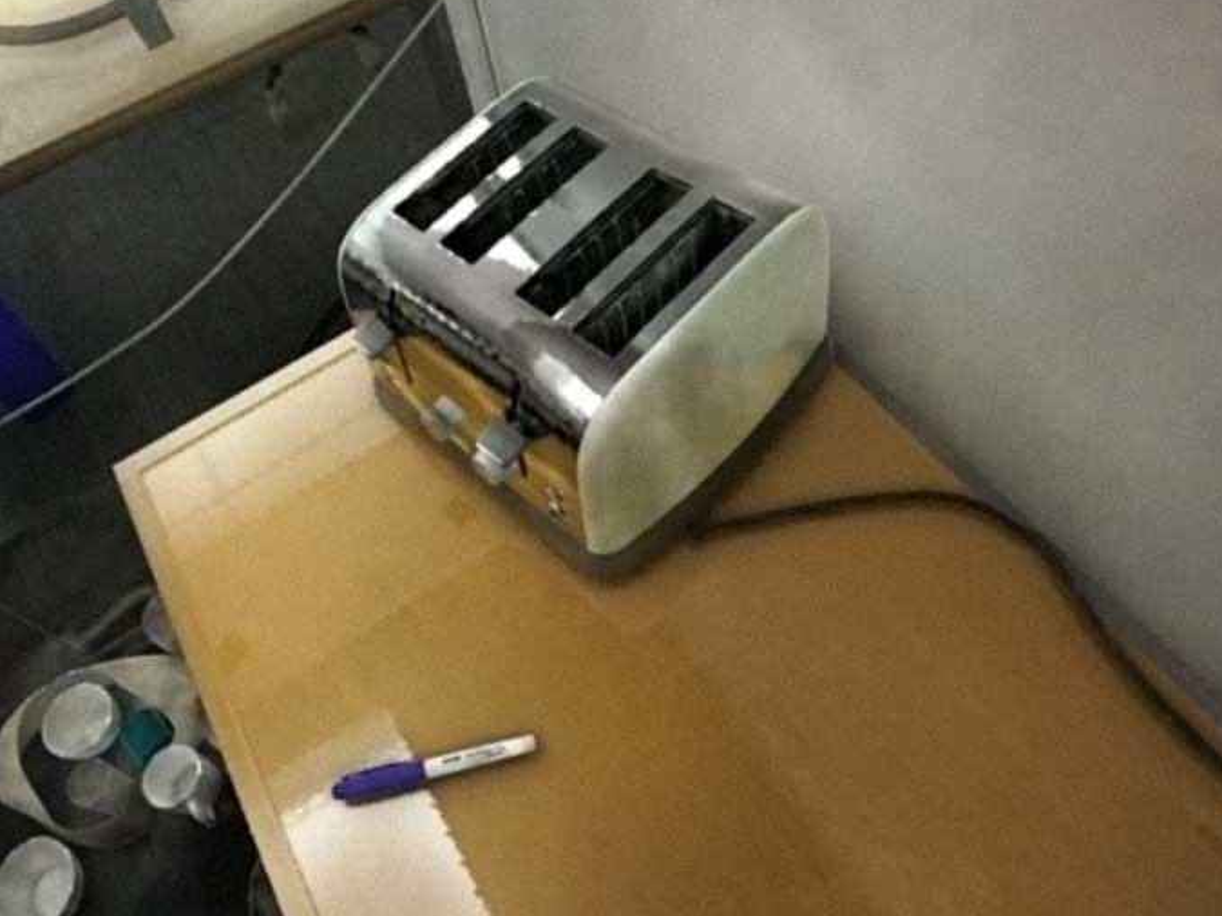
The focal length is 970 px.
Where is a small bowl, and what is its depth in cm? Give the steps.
Position in the image: (87, 725)
Edge pixels: (43, 721), (119, 721)
Size in pixels = 119 - 43 = 76 px
Actual size ≈ 12.3 cm
Depth = focal length × actual size / size in pixels = 970 × 12.3 / 76 = 157.0 cm
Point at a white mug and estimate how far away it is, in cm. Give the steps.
Position in the image: (194, 775)
Edge pixels: (146, 766), (218, 794)
Size in pixels = √((218 - 146)² + (794 - 766)²) = 77 px
Actual size ≈ 11.8 cm
Depth = focal length × actual size / size in pixels = 970 × 11.8 / 77 = 148.6 cm
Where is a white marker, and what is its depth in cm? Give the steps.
Position in the image: (496, 753)
Edge pixels: (425, 769), (535, 742)
Size in pixels = √((535 - 425)² + (769 - 742)²) = 113 px
Actual size ≈ 7.3 cm
Depth = focal length × actual size / size in pixels = 970 × 7.3 / 113 = 62.7 cm
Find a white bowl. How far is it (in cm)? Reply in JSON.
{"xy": [44, 902], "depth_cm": 144.2}
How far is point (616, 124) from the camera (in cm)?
68.8
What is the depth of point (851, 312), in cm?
77.2
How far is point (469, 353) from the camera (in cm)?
62.3
